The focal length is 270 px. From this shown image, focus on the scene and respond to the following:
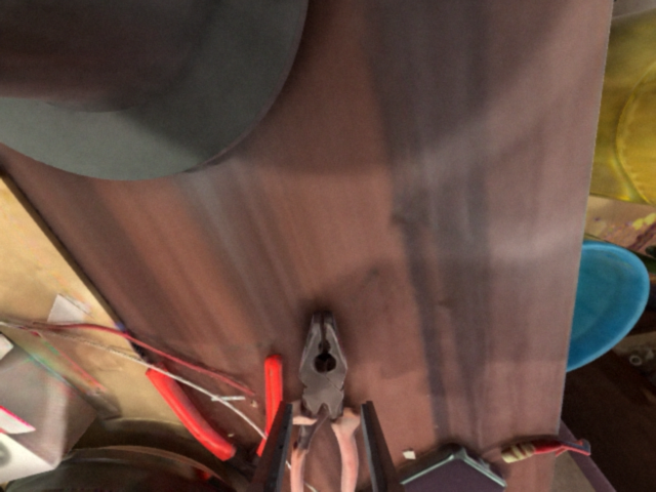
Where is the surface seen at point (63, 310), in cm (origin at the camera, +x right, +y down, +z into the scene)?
(-15.2, 3.7, 15.5)

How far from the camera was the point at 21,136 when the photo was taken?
0.105 m

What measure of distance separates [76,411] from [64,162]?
17.4 centimetres

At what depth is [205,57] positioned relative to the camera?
0.092m

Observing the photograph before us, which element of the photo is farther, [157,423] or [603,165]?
[603,165]

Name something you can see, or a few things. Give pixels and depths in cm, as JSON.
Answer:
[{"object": "red handled pliers", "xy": [239, 459], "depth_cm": 21.3}, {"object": "pink handled pliers", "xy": [330, 386], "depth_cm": 17.0}, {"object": "loose paper scrap", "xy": [69, 314], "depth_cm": 15.6}]

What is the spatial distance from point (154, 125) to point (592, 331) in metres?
0.681

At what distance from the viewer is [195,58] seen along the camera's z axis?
9.2 centimetres

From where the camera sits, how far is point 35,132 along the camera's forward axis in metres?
0.104

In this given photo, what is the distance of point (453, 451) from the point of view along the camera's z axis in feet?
0.685

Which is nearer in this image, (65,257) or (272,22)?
(272,22)

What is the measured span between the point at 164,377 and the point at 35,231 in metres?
0.108

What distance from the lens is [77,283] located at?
149 millimetres

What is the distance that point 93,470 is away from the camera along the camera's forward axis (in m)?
0.169

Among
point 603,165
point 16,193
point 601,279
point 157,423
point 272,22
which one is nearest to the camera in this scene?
point 272,22

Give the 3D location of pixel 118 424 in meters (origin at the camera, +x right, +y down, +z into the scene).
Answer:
(-0.157, 0.134, 0.203)

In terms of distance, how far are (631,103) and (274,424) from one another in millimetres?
684

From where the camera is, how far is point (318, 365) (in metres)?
0.169
